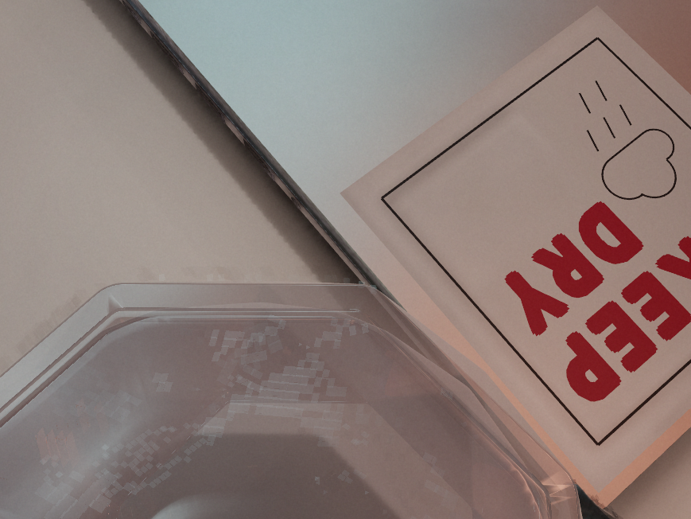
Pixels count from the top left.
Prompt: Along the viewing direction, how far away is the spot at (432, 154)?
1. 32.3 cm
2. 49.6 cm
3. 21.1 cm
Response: 3

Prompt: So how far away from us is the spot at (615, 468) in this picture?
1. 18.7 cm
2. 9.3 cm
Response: 1

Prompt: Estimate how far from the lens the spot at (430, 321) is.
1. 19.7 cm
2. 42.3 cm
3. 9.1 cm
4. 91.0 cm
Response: 1

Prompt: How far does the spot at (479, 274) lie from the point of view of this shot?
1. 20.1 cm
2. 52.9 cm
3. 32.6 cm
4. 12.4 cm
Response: 1

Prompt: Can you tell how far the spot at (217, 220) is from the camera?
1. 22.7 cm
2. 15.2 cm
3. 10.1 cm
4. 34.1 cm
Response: 1

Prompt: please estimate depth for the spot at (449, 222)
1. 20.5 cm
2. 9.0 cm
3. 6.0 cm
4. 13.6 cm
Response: 1

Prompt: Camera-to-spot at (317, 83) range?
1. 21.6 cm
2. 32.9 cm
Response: 1

